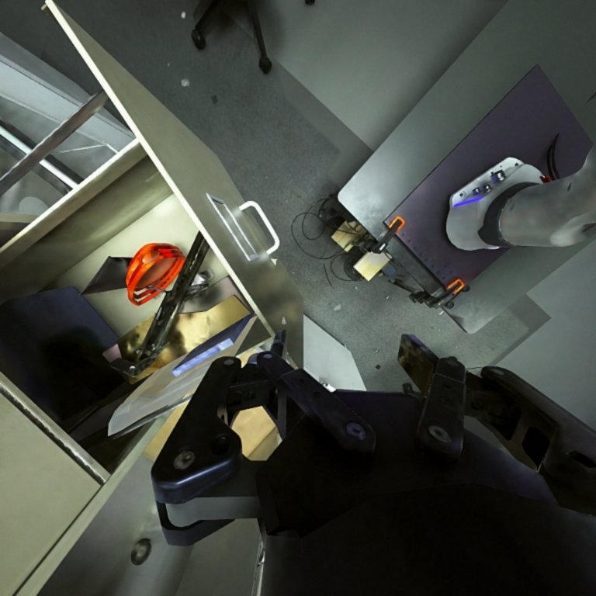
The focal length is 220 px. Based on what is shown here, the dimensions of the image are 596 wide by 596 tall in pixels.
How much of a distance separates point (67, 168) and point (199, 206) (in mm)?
699

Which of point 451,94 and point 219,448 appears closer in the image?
point 219,448

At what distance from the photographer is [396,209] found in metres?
0.581

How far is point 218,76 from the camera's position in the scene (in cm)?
123.5

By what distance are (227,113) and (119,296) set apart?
4.356 ft

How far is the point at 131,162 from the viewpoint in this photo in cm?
30.5

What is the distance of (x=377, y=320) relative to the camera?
1.605 meters

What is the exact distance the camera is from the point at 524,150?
1.752 ft

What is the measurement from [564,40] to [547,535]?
3.106 ft

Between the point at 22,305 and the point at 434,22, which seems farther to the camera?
the point at 434,22

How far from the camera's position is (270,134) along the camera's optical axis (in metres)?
1.305

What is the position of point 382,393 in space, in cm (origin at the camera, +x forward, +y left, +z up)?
(9.2, -3.6, -4.0)

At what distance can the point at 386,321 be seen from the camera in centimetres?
160.5

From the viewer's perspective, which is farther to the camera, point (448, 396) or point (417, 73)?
point (417, 73)

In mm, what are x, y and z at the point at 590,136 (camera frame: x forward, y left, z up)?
(531, -717, 396)

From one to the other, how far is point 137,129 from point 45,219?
277mm

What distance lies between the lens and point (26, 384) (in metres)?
0.438
